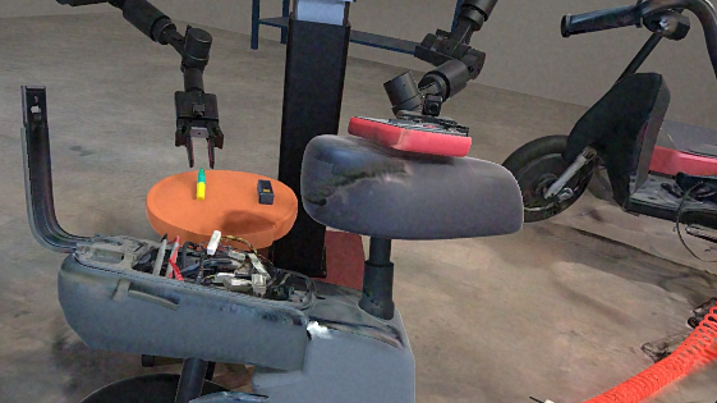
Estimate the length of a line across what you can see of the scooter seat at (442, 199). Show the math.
True size ≈ 28.0 cm
Opposite edges: (300, 175), (523, 214)
Size in the image = √((523 - 300)² + (214 - 175)²) = 226 px
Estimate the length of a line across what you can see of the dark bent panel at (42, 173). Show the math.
True size ≈ 18.9 cm
Opposite edges: (21, 102), (66, 253)
Size in the image = √((66 - 21)² + (253 - 102)²) = 158 px
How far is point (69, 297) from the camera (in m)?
0.651
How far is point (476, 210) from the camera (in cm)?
61.4
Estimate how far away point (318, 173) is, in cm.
59.3
